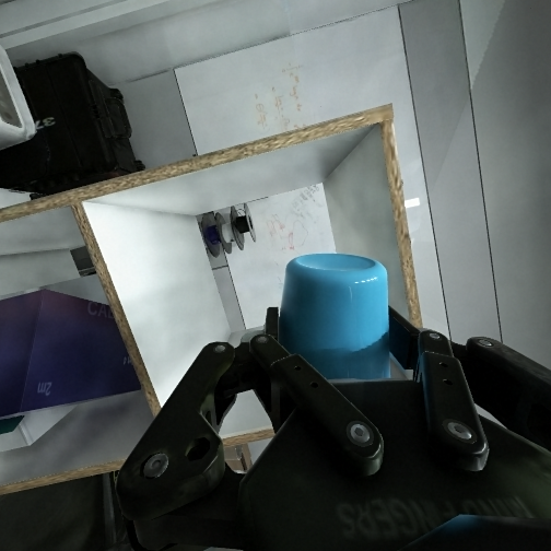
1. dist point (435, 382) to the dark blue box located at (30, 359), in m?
Straight line: 0.377 m.
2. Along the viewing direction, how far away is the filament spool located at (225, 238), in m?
I'd say 1.108 m.
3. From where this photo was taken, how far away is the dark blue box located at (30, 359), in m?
0.266 m, roughly.
